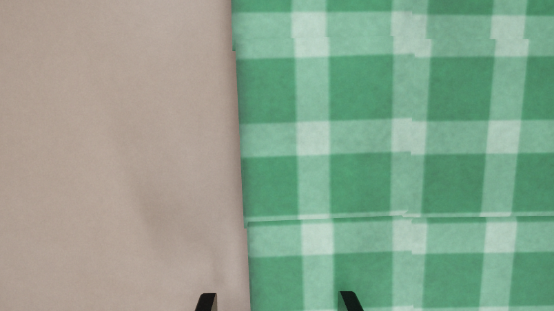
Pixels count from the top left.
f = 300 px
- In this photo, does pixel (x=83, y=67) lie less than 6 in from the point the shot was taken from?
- yes
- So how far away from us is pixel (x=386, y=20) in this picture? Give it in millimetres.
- Roughly 118 mm from the viewpoint.
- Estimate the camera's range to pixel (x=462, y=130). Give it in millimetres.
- Maybe 127 mm.
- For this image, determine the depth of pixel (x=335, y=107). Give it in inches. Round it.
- That's 5 in.
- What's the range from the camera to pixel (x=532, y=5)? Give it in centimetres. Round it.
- 12 cm, roughly.
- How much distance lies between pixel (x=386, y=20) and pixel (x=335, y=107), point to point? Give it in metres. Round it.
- About 0.04 m.
